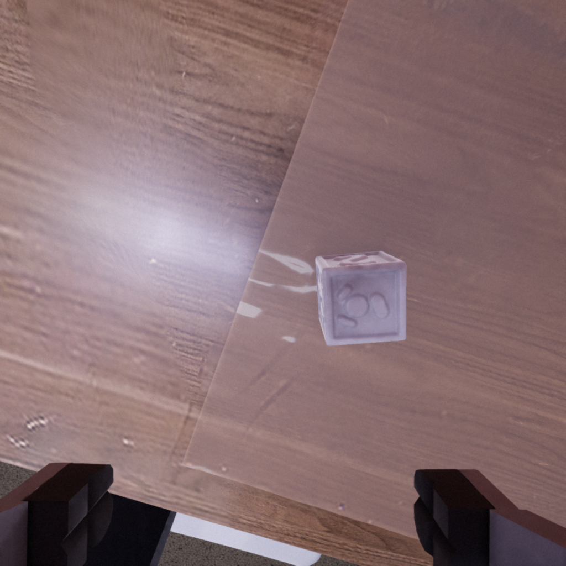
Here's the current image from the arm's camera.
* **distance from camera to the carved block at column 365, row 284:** 20.2 cm
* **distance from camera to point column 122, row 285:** 26.0 cm
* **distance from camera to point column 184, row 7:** 21.5 cm
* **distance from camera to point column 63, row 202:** 24.6 cm
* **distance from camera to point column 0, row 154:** 23.8 cm
